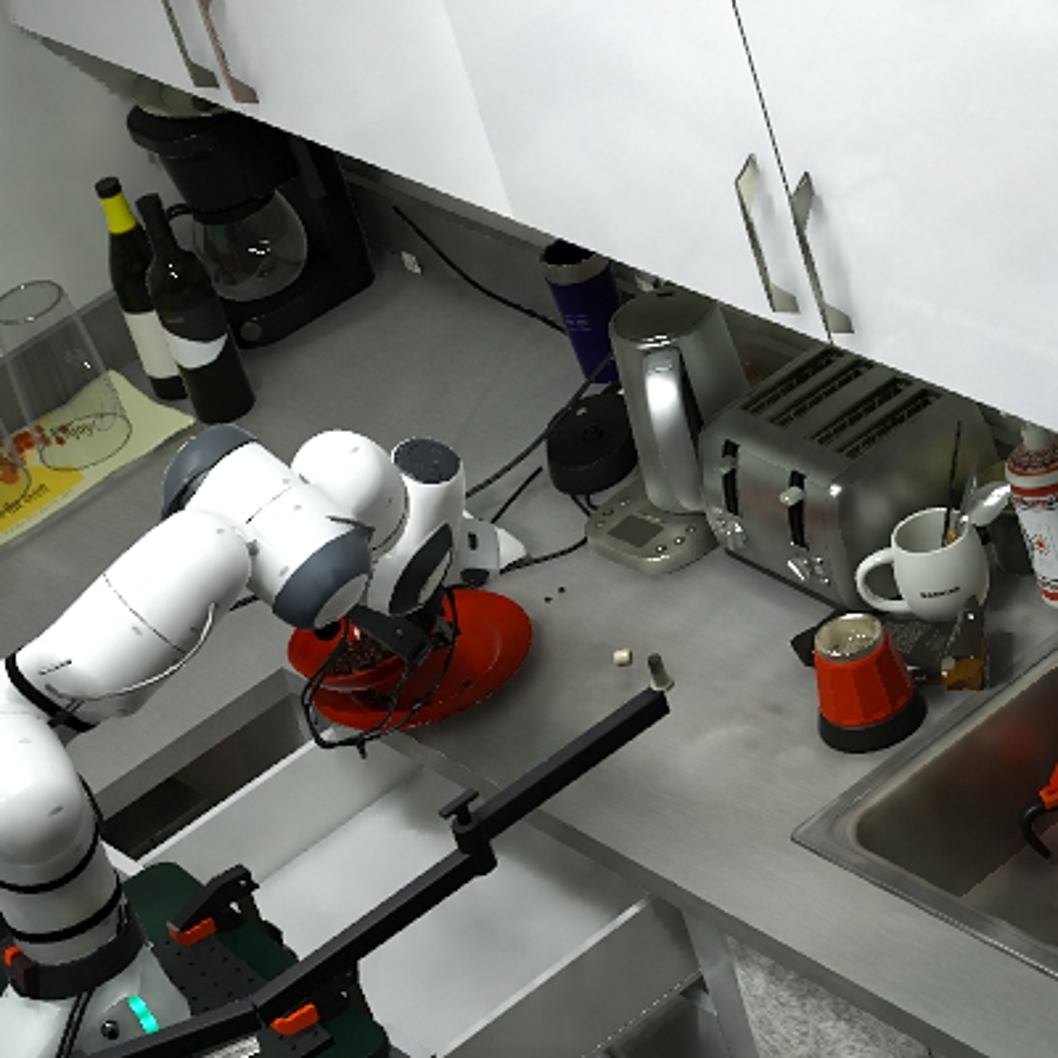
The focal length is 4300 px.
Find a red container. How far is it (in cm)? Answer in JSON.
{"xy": [884, 718], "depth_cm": 442.8}
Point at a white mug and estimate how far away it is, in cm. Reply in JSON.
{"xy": [935, 596], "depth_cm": 453.2}
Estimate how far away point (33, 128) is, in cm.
535.4
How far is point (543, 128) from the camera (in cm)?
438.0
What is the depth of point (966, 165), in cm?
381.7
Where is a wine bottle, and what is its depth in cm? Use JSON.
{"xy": [218, 387], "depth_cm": 530.4}
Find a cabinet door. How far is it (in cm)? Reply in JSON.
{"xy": [964, 165], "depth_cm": 382.0}
